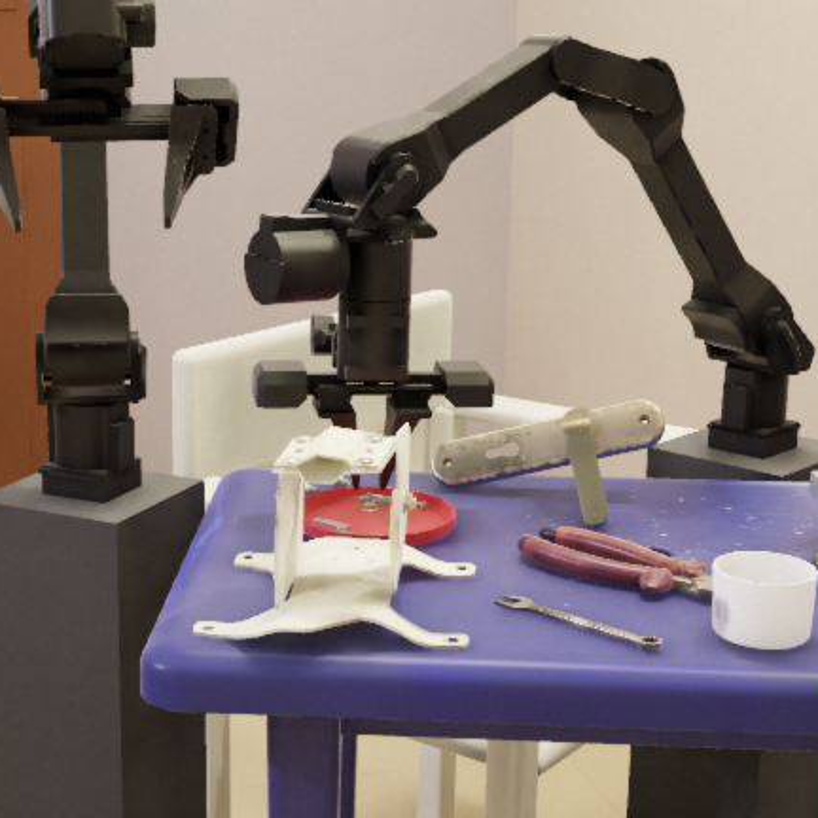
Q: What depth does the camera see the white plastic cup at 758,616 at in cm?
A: Around 108.5 centimetres.
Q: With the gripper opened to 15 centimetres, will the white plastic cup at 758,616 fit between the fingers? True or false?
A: true
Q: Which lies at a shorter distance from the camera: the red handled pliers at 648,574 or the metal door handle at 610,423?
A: The red handled pliers is closest.
